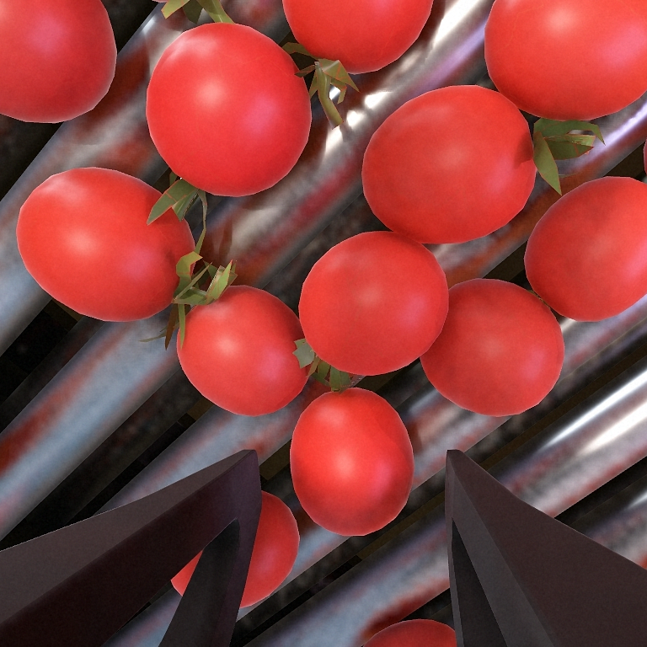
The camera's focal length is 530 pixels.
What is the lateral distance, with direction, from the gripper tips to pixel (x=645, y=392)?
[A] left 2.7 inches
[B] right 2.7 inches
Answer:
B
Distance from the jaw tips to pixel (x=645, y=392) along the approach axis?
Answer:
0.7 inches
